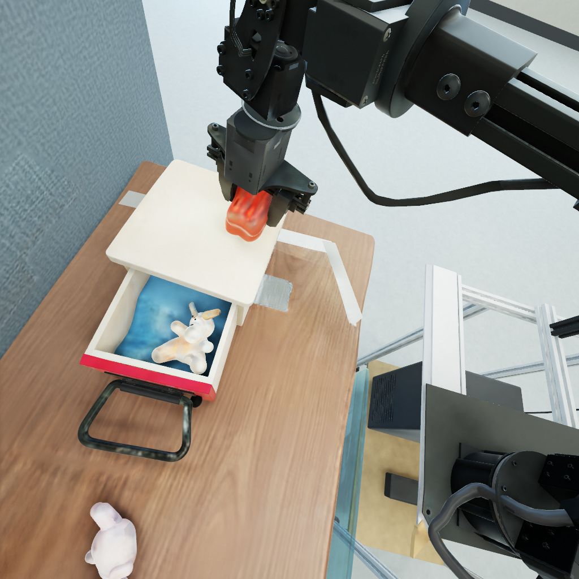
Can you see whether the pink plush rabbit seen at (117, 536) or the point at (240, 438) is farther from the camera?

the point at (240, 438)

Can you see whether the point at (311, 424) or the drawer seen at (167, 387) is farther from the camera?

the point at (311, 424)

Can you see whether the plush toy animal seen at (190, 354) or the point at (441, 59) is farther from the camera?

the plush toy animal seen at (190, 354)

Can you see whether the point at (296, 266) or the point at (423, 506) is farther from the camera?

the point at (296, 266)

Can you see whether the point at (215, 251) or the point at (413, 423) is farther from the camera?

the point at (413, 423)

distance the plush toy animal seen at (190, 354) and the point at (413, 423)
[cm]

~59.8 centimeters

How far is the pink plush rabbit seen at (117, 536) away from the drawer seen at (167, 387) in cm?

~12.9 centimeters

